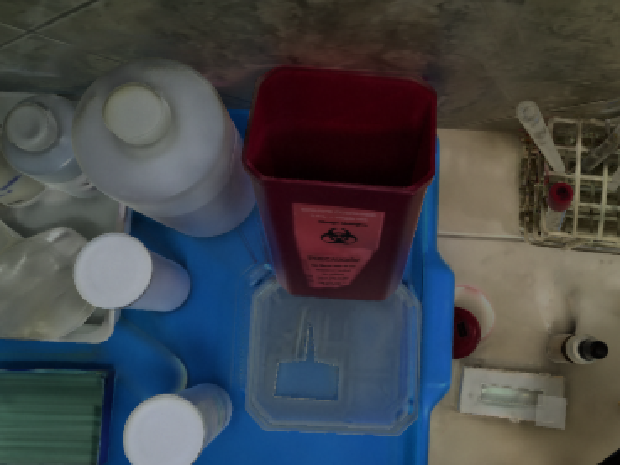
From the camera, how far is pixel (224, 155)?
444 mm.
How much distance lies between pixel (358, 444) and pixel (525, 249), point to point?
194 mm.
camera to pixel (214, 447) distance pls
599 mm.
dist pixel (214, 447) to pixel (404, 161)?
249 mm.
